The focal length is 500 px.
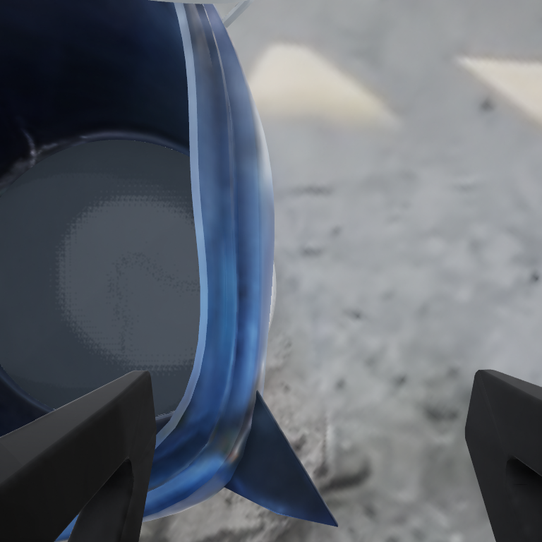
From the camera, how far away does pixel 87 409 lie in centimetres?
6.1

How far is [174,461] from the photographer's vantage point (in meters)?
0.119

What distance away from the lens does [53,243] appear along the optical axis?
1.098ft

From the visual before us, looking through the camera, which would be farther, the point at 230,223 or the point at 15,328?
the point at 15,328

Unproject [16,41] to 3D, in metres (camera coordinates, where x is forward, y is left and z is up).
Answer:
(0.243, 0.123, 0.110)

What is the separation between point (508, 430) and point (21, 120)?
0.312 metres

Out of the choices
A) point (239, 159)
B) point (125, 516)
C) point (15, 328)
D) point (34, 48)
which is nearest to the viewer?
point (125, 516)

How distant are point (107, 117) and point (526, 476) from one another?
30.7 centimetres

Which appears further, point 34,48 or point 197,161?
point 34,48

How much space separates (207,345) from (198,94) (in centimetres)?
5.8

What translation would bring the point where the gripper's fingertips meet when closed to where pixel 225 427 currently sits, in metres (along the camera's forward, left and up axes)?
(0.045, 0.019, -0.018)

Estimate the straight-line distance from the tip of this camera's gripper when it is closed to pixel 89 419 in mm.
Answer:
41

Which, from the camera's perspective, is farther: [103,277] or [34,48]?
[103,277]

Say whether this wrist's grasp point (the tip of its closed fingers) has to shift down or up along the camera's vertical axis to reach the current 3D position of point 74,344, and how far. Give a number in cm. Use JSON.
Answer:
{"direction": "down", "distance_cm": 2.5}

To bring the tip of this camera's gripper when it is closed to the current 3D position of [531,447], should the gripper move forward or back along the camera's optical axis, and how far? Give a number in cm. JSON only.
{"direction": "back", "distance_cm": 2.1}

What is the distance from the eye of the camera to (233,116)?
0.139 meters

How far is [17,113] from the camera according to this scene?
29.3 centimetres

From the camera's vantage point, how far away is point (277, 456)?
14.2 cm

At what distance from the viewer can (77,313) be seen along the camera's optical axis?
13.00 inches

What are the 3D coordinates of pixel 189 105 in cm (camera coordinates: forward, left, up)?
(11.8, 1.9, 3.9)

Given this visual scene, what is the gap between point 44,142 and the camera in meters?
0.327

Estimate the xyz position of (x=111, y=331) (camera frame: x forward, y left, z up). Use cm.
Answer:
(33.0, 10.5, -4.0)

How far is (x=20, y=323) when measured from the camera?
0.327 meters

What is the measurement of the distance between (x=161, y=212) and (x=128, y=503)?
0.937ft

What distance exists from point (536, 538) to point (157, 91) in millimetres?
250

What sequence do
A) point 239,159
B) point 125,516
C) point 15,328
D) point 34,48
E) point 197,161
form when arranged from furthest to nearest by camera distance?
point 15,328, point 34,48, point 239,159, point 197,161, point 125,516
